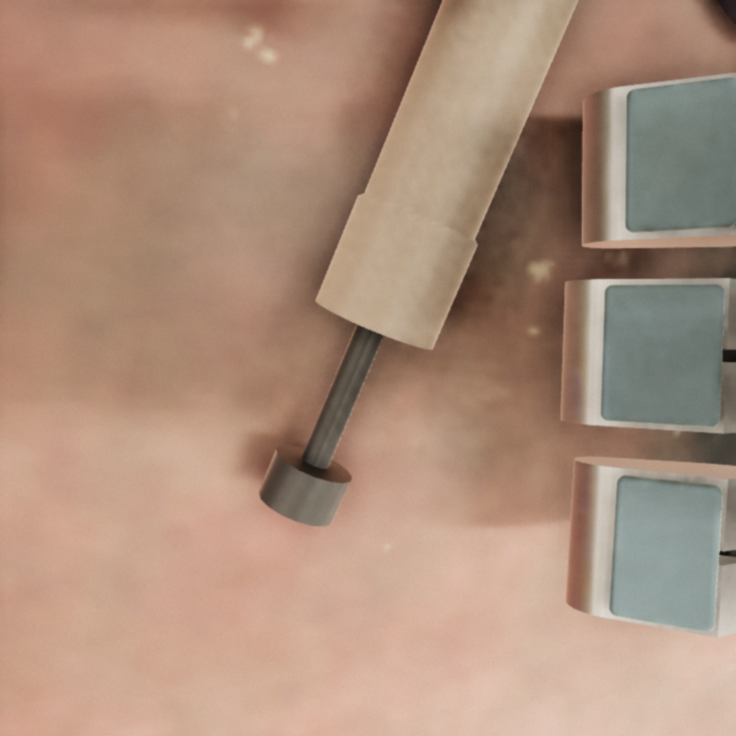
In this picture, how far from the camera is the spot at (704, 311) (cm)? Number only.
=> 12.3
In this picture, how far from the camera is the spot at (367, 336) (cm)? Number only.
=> 13.0
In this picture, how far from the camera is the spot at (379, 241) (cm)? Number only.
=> 12.1
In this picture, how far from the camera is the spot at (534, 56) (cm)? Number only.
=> 11.8
